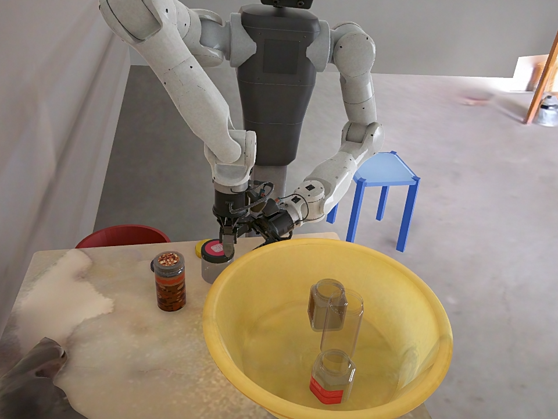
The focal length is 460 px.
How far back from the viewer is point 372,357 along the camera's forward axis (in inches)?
38.15

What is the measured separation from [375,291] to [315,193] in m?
0.31

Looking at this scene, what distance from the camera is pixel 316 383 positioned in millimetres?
858

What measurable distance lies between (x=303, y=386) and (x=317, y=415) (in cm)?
20.7

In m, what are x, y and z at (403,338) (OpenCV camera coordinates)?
(0.268, 0.277, 0.968)

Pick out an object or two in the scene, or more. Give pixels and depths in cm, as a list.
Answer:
- jar (167, 297): 102.4 cm

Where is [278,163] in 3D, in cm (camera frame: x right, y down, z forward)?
(-0.2, -13.5, 134.3)

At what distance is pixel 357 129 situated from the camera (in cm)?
137.6

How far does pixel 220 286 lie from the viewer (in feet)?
3.04

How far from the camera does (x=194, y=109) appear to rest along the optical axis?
0.90m

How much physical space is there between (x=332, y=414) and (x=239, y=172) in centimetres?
53.2

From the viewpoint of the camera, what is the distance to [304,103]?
1.24 metres

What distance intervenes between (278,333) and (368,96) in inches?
28.06

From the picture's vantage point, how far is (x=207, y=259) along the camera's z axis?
43.13 inches

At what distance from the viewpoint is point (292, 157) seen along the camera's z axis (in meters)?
1.34

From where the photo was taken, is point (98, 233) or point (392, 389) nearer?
point (392, 389)

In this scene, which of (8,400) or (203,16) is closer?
(8,400)

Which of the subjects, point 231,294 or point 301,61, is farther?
point 301,61
